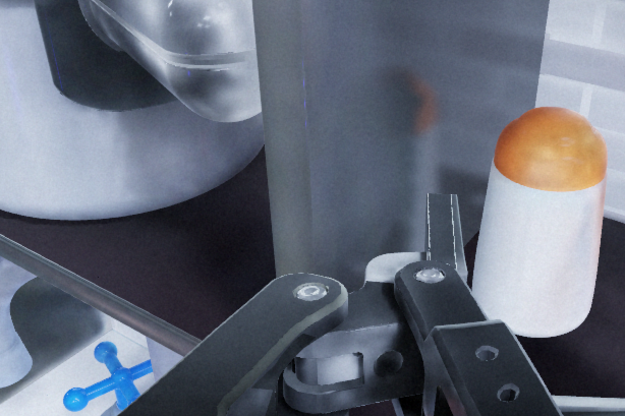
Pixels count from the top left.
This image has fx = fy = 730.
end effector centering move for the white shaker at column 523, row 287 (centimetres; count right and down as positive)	[0.0, 2.1]
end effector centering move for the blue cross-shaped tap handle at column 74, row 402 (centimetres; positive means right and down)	[-20.1, 16.5]
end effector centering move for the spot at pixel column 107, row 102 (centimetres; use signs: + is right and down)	[-12.0, -1.7]
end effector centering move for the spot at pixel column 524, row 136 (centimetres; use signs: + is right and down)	[-0.2, -1.8]
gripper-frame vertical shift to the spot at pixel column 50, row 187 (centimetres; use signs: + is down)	1.2
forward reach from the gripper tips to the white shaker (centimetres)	1.3
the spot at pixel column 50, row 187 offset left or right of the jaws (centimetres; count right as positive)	-14.4
